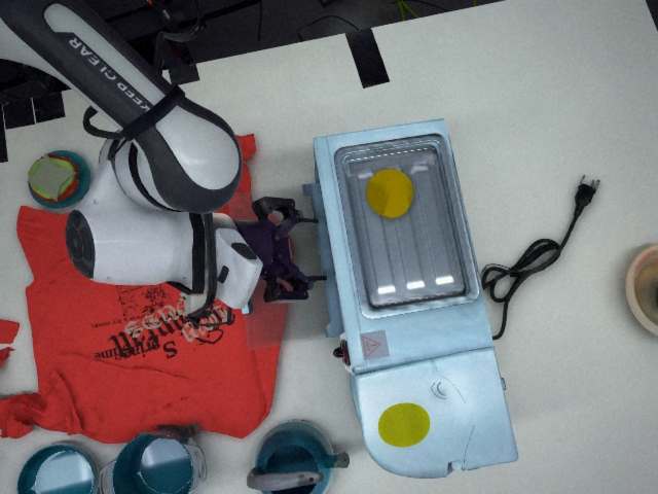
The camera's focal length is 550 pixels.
Of the two, the grey four-pointed slice @ (48, 169) and the mustard-yellow disc @ (389, 202), which one is farther back? -> The grey four-pointed slice
The teal kettle @ (299, 460) is how far from the camera? -> Around 0.848 m
what is distance of the black power cord @ (588, 192) to the camera -> Around 0.927 m
Please tell me the depth of the light blue toaster oven @ (431, 416) as seen from the camera. -> Around 0.664 m
